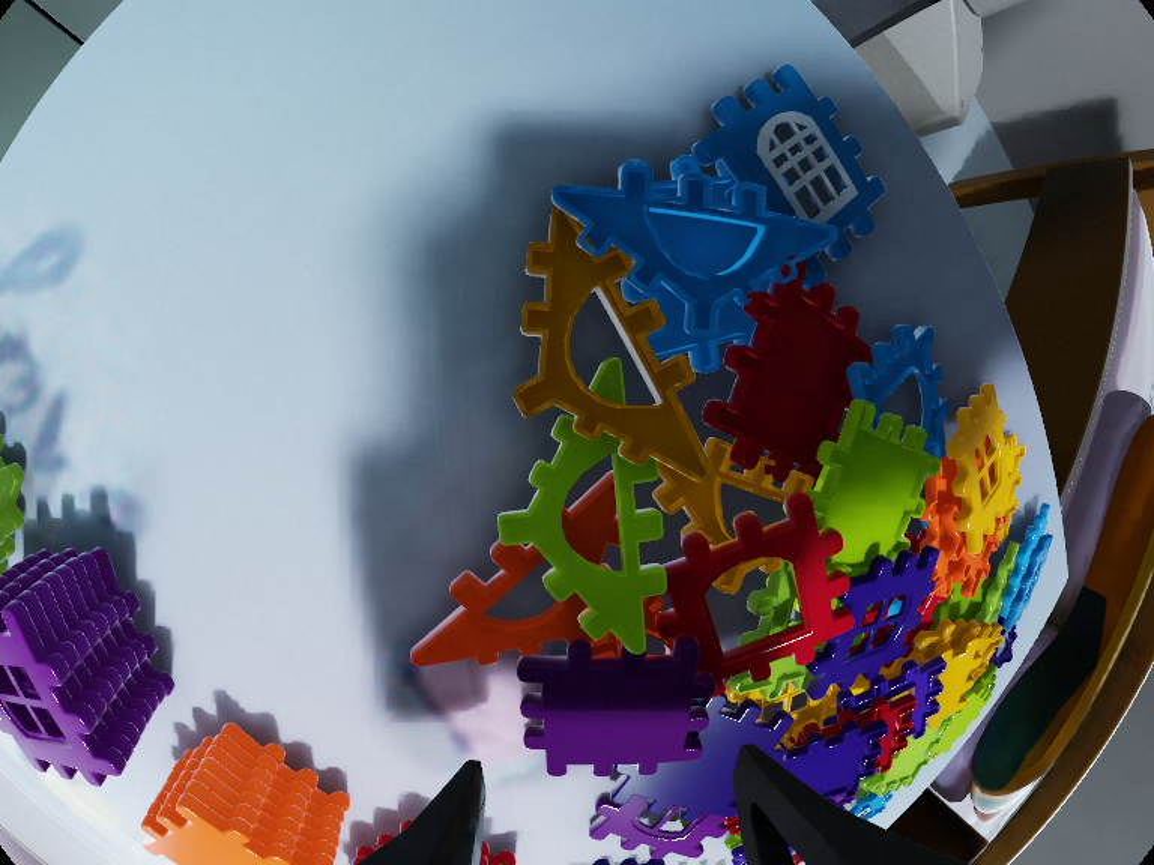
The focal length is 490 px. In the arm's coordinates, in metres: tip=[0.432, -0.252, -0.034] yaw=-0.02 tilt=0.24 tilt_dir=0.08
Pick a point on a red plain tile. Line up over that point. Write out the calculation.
Red plain tile: pixel (765, 397)
Spot straight below the gripper: (586, 713)
Error right in the picture ≈ 0.046 m
Error up in the picture ≈ 0.087 m
Picture right, in the arm's axes = (cos(yaw), sin(yaw)) = (cos(-0.02), sin(-0.02)) = (1.000, -0.020)
Picture up, in the arm's axes = (-sin(yaw), cos(yaw)) = (0.020, 1.000)
Move = error right × picture right + error up × picture up = 0.046 × (1.000, -0.020) + 0.087 × (0.020, 1.000) = (0.048, 0.086) m
Goal = tip + move = (0.432, -0.252) + (0.048, 0.086) = (0.480, -0.166) m
Distance to move = √(0.048² + 0.086²) = 0.098 m
Lined up before moving (within 0.02 m)? 0.098 ≥ 0.02, so no
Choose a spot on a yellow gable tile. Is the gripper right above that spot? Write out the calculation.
Yellow gable tile: pixel (667, 427)
Spot straight below the gripper: (586, 713)
Error right in the picture ≈ 0.017 m
Error up in the picture ≈ 0.081 m
Picture right, in the arm's axes = (cos(yaw), sin(yaw)) = (cos(-0.02), sin(-0.02)) = (1.000, -0.020)
Picture up, in the arm's axes = (-sin(yaw), cos(yaw)) = (0.020, 1.000)
Move = error right × picture right + error up × picture up = 0.017 × (1.000, -0.020) + 0.081 × (0.020, 1.000) = (0.019, 0.081) m
Goal = tip + move = (0.432, -0.252) + (0.019, 0.081) = (0.451, -0.171) m
Distance to move = √(0.019² + 0.081²) = 0.083 m
Lined up (within 0.02 m)? 0.083 ≥ 0.02, so no
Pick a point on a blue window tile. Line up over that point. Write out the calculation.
Blue window tile: pixel (737, 152)
Spot straight below the gripper: (586, 713)
Error right in the picture ≈ 0.037 m
Error up in the picture ≈ 0.149 m
Picture right, in the arm's axes = (cos(yaw), sin(yaw)) = (cos(-0.02), sin(-0.02)) = (1.000, -0.020)
Picture up, in the arm's axes = (-sin(yaw), cos(yaw)) = (0.020, 1.000)
Move = error right × picture right + error up × picture up = 0.037 × (1.000, -0.020) + 0.149 × (0.020, 1.000) = (0.040, 0.148) m
Goal = tip + move = (0.432, -0.252) + (0.040, 0.148) = (0.472, -0.104) m
Distance to move = √(0.040² + 0.148²) = 0.153 m
Lined up before moving (within 0.02 m)? 0.153 ≥ 0.02, so no
